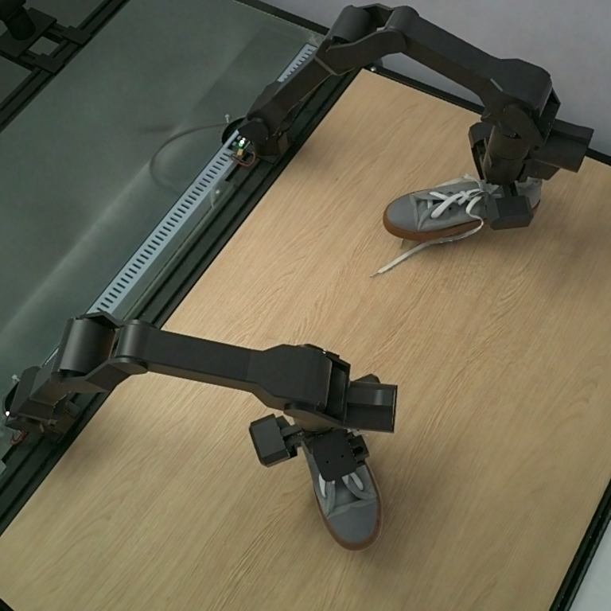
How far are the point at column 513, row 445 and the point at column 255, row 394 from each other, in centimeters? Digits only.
45.3
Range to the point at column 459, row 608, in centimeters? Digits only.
91.7
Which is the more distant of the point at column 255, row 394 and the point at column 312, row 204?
point at column 312, row 204
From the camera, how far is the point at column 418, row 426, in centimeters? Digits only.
103.0
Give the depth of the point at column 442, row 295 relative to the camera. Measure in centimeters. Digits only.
112.0
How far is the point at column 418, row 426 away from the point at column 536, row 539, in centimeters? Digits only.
22.3
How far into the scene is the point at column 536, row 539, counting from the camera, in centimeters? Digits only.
94.4
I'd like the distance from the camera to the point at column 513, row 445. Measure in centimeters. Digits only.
100.3
